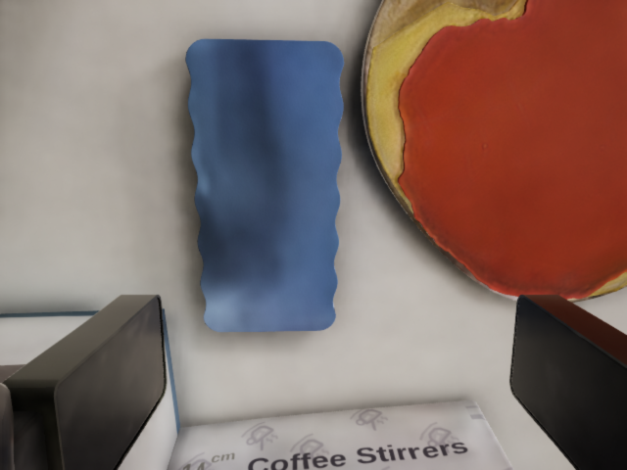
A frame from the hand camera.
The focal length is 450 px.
Along the viewing direction, how far away is the spot at (249, 5)? [inches] A rough figure will do. Use a full sentence.
The spot at (249, 5) has a depth from the camera of 6 inches.
What's nearer the camera in this picture, the spot at (336, 266) or the blue board eraser at pixel (279, 92)? Use a full sentence.
Of the two, the spot at (336, 266) and the blue board eraser at pixel (279, 92), the one nearest the camera is the blue board eraser at pixel (279, 92).
Which is farther from the spot the photo was taken from, the spot at (445, 61) or the spot at (55, 306)? Use a full sentence.
When the spot at (445, 61) and the spot at (55, 306) are compared by camera distance, the farther is the spot at (55, 306).
Can you tell how far the spot at (337, 370) is from the camera? [inches] A rough figure will do. Use a full sentence.
The z-distance from the camera to the spot at (337, 370) is 8 inches.
How far is the spot at (472, 253) from where the picture was taken? [inches] A rough figure will do. Use a full sentence.
Measured from the camera, the spot at (472, 253) is 7 inches away.
